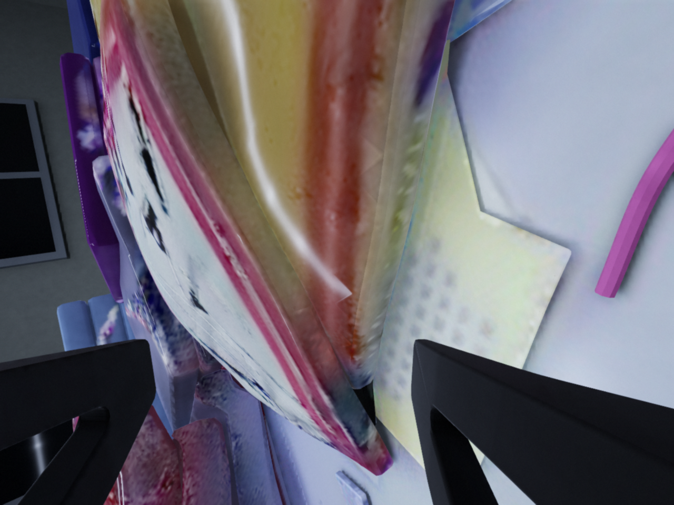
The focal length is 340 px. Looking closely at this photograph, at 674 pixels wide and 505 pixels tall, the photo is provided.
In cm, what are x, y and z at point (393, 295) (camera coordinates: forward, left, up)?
(21.6, -3.6, -2.8)

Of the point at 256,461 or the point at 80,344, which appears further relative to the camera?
the point at 80,344

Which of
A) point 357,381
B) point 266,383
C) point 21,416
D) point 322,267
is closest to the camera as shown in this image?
point 21,416

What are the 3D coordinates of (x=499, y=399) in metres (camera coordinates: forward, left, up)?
(0.037, -0.018, -0.016)

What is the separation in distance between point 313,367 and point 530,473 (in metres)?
0.184

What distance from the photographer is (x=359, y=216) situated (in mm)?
165

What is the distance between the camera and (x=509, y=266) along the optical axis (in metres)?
0.151

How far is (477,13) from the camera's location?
142 mm

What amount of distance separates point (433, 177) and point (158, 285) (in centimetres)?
30.6

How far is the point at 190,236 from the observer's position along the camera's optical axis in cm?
20.4

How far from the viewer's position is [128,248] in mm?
459

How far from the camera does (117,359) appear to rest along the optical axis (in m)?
0.062

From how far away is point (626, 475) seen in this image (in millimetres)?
22

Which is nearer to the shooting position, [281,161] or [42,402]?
[42,402]

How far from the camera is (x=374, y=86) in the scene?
13.9cm

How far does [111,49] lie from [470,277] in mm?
220
